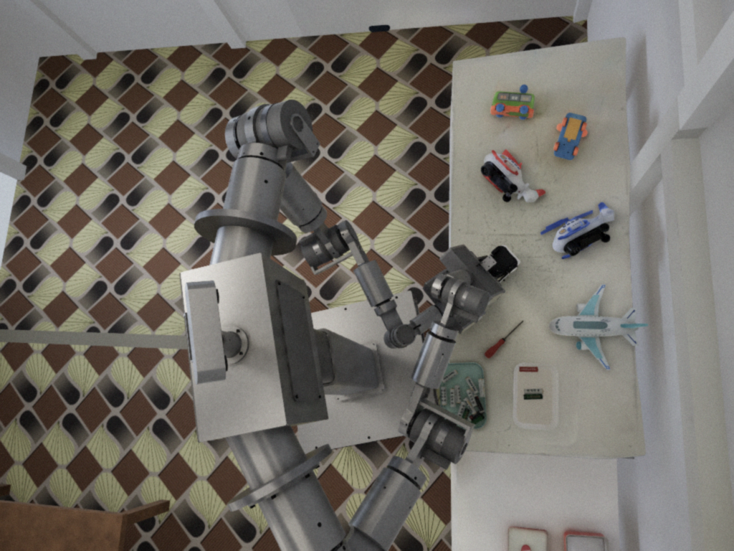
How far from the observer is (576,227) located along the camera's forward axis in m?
1.53

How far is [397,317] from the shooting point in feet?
5.07

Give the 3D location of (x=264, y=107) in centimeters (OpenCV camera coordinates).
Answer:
(-22.9, -37.4, 125.4)

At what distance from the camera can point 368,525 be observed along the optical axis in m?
1.14

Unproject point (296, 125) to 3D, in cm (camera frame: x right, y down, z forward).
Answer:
(-15.6, -33.1, 124.2)

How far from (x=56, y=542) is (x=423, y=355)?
1.81m

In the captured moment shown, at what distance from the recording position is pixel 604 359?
1.47 meters

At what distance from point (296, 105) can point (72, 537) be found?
1.92m

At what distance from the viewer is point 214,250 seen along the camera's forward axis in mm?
1165

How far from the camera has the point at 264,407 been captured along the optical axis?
100.4 centimetres

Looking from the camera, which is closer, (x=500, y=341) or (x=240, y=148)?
(x=240, y=148)

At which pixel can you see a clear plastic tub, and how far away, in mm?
(542, 415), 1510 mm

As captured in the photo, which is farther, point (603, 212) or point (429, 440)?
point (603, 212)

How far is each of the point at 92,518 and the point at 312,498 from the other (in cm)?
155.6

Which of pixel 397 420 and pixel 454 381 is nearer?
pixel 454 381

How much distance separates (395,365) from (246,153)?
1.11 meters

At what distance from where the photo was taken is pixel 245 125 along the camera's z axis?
124.8cm

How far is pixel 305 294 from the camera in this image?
1316 mm

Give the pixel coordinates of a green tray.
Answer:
(469, 366)
